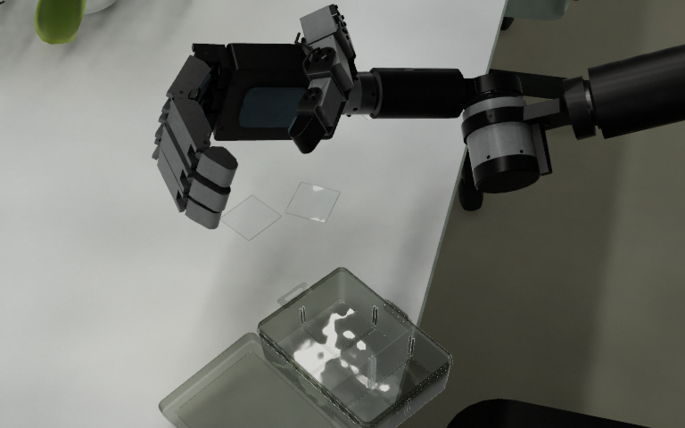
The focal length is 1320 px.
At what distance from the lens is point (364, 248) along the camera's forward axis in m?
1.42

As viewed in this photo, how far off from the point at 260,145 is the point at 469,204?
0.97 meters

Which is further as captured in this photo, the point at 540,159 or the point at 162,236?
the point at 162,236

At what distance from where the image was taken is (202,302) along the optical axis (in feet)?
4.50

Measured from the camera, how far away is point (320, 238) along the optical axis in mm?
1433

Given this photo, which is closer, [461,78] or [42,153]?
[461,78]

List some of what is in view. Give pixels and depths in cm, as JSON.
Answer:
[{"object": "clear divider", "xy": [300, 205], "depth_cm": 146.4}]

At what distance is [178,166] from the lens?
3.855ft

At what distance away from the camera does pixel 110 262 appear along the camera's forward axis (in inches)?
55.57

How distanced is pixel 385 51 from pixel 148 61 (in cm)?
29.4

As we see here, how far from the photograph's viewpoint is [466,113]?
4.339 ft

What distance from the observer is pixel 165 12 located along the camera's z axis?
5.587ft

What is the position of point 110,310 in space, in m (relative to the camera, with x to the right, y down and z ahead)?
(-0.240, 0.100, 1.366)

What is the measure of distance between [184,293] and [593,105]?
46.0 cm

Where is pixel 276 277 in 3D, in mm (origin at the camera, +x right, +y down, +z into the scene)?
(-69, 67, 1395)

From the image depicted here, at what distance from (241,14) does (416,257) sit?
0.46 meters

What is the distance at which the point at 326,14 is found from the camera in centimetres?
121.8

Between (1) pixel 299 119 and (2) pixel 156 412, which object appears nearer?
(1) pixel 299 119
